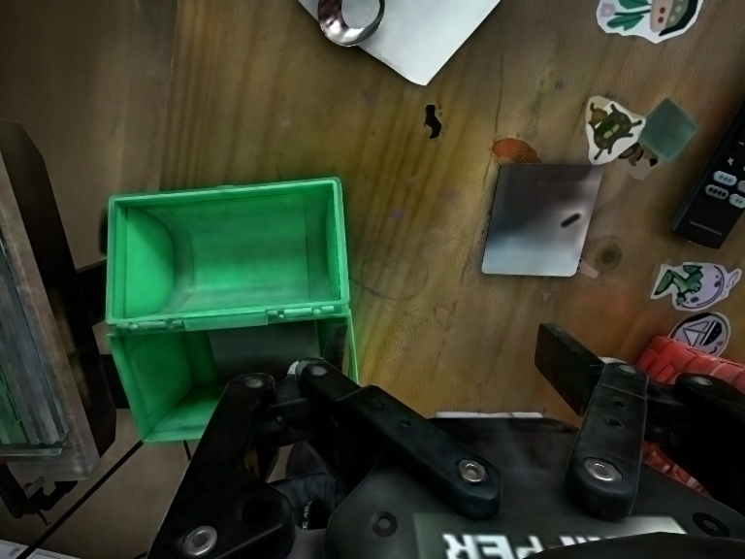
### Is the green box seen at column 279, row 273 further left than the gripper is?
Yep.

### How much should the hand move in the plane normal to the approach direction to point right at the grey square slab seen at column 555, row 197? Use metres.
Right 0.091 m, up 0.058 m.

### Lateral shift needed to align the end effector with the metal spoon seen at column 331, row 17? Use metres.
Left 0.055 m.

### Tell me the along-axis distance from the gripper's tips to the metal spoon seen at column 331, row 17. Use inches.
3.1 in.

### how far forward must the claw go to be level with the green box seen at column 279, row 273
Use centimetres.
7.4 cm.

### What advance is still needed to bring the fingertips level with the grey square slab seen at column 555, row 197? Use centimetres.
8.4 cm.

